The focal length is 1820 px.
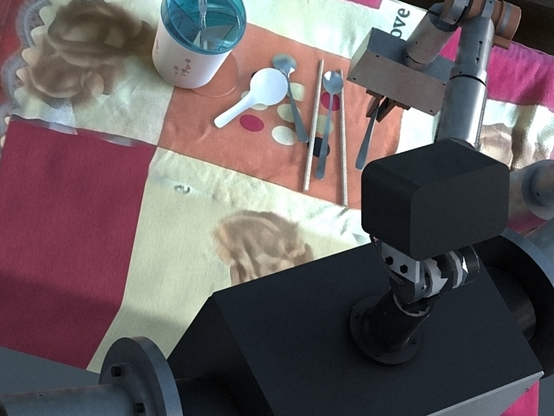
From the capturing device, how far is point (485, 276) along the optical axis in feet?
5.785

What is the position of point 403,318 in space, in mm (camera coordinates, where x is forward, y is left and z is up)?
(1622, -113, -98)

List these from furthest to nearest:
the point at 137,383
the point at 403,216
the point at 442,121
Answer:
the point at 442,121
the point at 137,383
the point at 403,216

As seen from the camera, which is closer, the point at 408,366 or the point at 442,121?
the point at 408,366

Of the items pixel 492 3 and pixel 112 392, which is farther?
pixel 492 3

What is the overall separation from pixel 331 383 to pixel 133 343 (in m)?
0.182

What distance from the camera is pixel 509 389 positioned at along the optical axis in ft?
5.631

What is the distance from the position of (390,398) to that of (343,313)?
0.301ft

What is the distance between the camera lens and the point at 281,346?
164.2 cm

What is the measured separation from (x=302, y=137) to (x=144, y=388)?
1.137 meters

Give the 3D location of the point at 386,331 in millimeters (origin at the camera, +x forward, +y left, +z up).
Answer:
(1647, -99, -112)

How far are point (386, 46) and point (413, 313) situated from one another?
3.284 feet

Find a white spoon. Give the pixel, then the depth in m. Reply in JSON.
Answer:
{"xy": [265, 92], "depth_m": 2.747}

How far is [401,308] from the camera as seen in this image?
162.5 cm

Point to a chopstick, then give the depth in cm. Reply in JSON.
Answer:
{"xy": [343, 168], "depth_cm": 271.8}

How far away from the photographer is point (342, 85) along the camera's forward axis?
2.799 meters

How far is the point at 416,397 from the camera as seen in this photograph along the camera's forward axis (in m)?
1.664

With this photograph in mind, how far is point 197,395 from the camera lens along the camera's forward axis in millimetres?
1653

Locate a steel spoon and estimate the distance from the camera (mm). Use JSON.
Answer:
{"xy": [283, 61], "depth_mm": 2779}

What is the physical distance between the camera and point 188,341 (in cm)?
170.8
